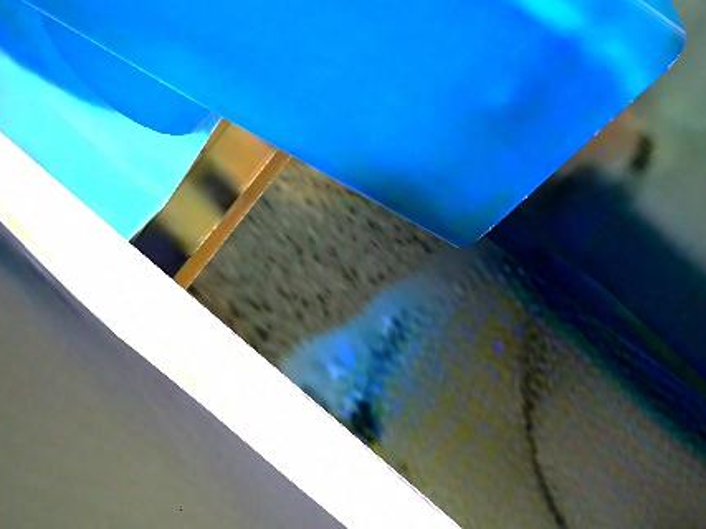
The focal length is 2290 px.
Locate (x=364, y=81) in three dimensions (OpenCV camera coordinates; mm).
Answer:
(2, -36, 453)

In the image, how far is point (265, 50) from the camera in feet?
1.453

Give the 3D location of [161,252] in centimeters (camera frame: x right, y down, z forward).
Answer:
(-13.5, -0.9, 161.2)

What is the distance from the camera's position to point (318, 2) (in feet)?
1.436

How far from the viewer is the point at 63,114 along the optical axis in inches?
17.61

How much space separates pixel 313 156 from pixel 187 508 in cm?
10.5

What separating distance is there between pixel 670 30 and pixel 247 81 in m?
0.087

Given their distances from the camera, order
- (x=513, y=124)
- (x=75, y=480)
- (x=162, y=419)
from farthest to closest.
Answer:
1. (x=513, y=124)
2. (x=162, y=419)
3. (x=75, y=480)

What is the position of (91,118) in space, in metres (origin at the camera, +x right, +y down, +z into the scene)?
(-0.052, -0.029, 0.453)

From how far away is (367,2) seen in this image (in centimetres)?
44.0

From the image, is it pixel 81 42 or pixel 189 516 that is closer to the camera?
pixel 189 516

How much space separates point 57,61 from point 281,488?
0.105m

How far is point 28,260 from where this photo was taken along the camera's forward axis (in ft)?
1.281

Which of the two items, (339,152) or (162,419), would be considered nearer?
(162,419)

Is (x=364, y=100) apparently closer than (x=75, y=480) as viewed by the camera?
No

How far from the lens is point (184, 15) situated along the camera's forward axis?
0.434 metres

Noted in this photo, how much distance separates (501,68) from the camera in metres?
0.457

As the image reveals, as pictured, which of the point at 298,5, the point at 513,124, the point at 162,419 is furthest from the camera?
the point at 513,124

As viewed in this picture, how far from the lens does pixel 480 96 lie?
461mm

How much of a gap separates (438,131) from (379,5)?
1.40 inches

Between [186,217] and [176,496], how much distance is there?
1.226 m

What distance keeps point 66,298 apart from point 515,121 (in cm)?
11.5

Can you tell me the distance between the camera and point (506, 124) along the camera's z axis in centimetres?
46.7
